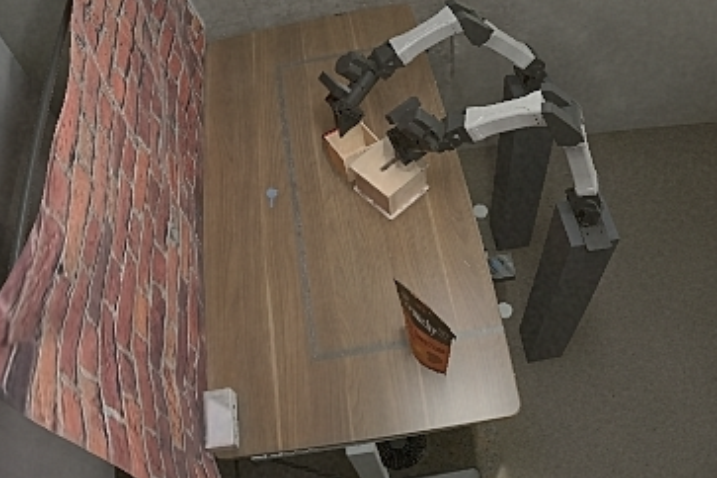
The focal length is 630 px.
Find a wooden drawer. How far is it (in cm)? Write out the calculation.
Position in the image: (362, 141)
Edges: (333, 161), (370, 131)
Apparent span = √((370 - 333)² + (161 - 131)²) = 48 px
Physical span ≈ 13.4 cm
Depth = focal length · physical span / apparent span = 630 · 13.4 / 48 = 175.9 cm
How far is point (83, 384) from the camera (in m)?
0.915
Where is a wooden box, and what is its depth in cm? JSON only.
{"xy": [398, 182], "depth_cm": 154.8}
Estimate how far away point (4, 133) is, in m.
1.887
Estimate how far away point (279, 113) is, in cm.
185.6
